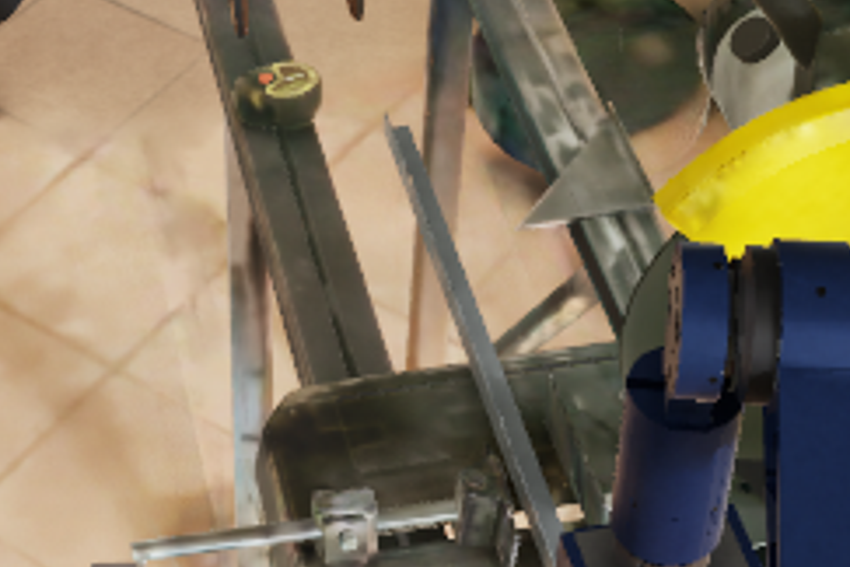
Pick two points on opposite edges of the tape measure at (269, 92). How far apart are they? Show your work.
Actual size ~ 7.4 cm
Opposite edges: (234, 92), (321, 92)
Apparent size = 321 - 234 = 87 px
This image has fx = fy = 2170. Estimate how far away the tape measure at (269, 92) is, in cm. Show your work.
Depth = focal length * actual size / apparent size = 2170 * 7.4 / 87 = 184.6 cm
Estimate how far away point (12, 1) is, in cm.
151.5
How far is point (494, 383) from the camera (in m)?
1.547
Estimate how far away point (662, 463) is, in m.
0.883
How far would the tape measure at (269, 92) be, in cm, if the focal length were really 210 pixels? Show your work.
Depth = focal length * actual size / apparent size = 210 * 7.4 / 87 = 17.9 cm
